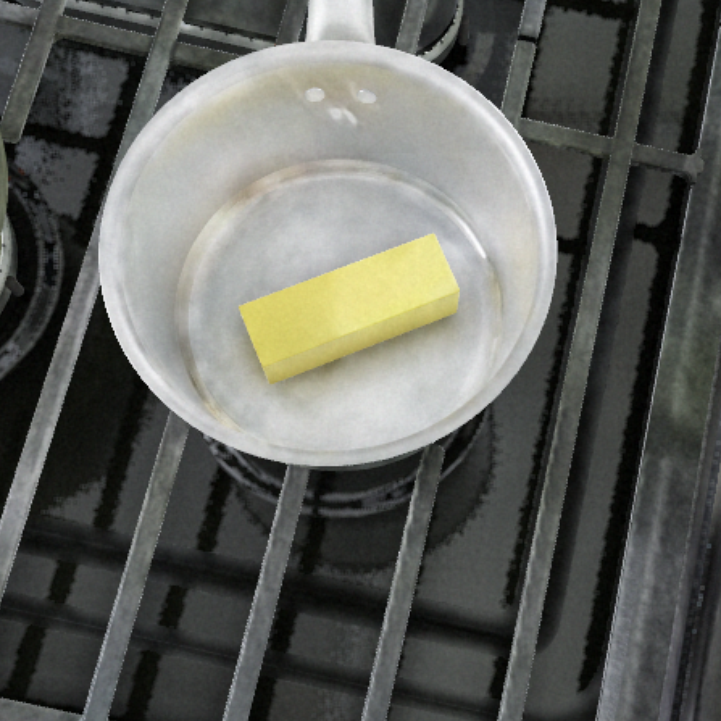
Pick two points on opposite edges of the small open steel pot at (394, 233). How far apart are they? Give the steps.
Actual span ≈ 15.2 cm
Edges: (185, 87), (538, 334)
Span in the image = √((538 − 185)² + (334 − 87)²) = 431 px
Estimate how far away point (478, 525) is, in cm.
53.4
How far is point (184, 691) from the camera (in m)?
0.481
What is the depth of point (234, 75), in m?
0.422
